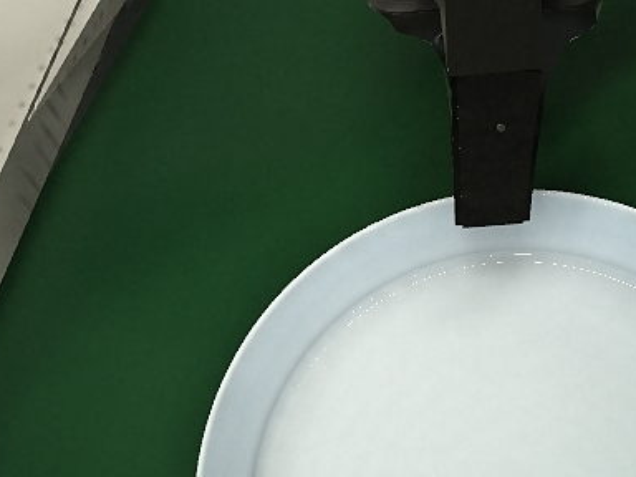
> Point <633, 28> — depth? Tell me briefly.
41.3cm, roughly.
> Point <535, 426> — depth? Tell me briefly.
36.8cm, roughly.
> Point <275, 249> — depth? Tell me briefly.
40.3cm, roughly.
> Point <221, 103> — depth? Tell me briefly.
42.4cm, roughly.
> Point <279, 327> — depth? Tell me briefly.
37.6cm, roughly.
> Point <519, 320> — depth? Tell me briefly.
38.0cm, roughly.
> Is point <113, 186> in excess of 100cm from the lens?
No
